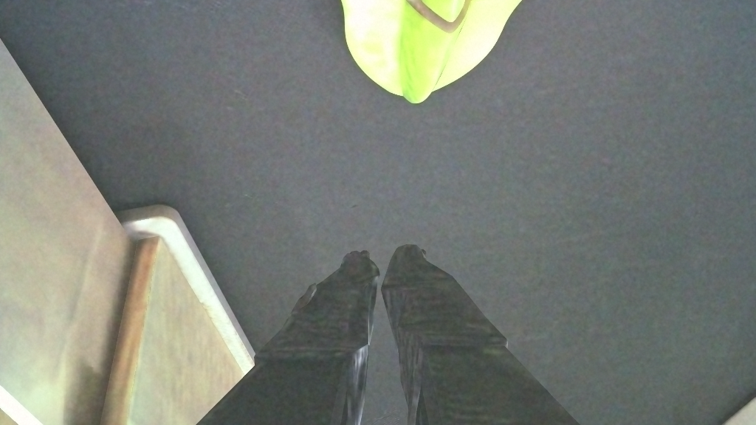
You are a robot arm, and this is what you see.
Only counting the approach direction, the spot at (181, 254) is forward of the fingertip plane by 10cm.
Measured left/right from the fingertips, the spot at (181, 254) sits 8cm to the left.
Lining my fingers up with the spot at (49, 242) takes a sideways move of 10cm to the left.
Measured from the fingertips, the spot at (52, 6) is 15cm away.
